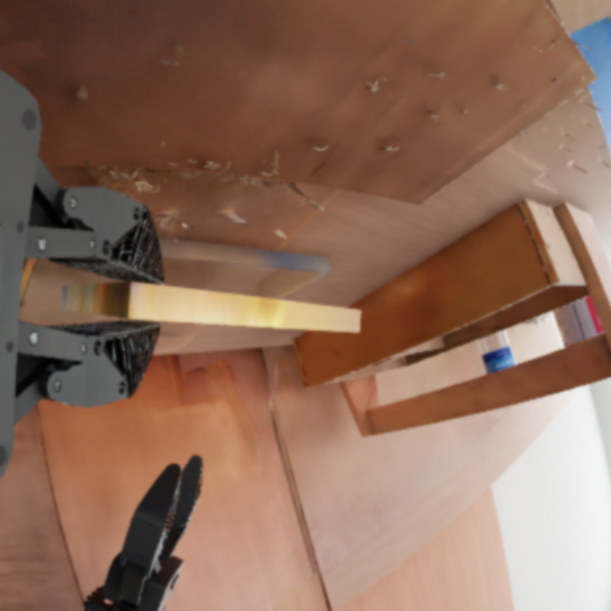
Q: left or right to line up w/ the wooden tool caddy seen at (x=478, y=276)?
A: right
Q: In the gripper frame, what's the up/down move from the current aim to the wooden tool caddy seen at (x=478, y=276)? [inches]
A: up 1.6 inches
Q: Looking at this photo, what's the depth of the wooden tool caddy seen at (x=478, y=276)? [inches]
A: 16.7 inches
